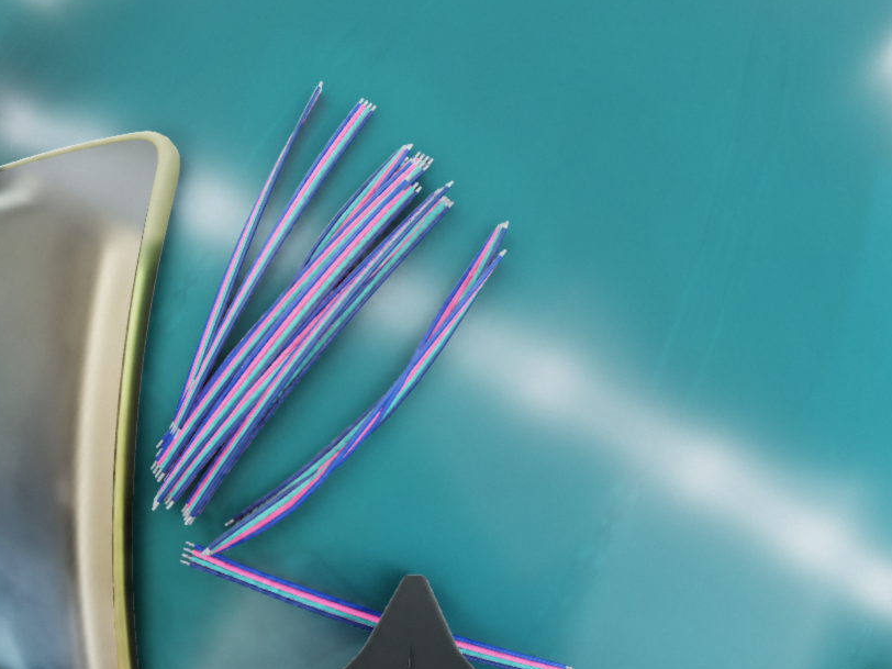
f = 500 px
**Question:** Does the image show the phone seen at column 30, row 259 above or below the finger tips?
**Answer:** Above

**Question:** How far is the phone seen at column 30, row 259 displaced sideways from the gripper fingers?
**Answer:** Left: 4.2 inches

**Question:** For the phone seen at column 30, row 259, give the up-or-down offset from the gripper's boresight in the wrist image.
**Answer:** Up: 3.0 inches

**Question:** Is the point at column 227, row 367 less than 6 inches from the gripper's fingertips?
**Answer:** Yes

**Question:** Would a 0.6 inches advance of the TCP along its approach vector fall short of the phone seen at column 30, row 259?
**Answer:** Yes

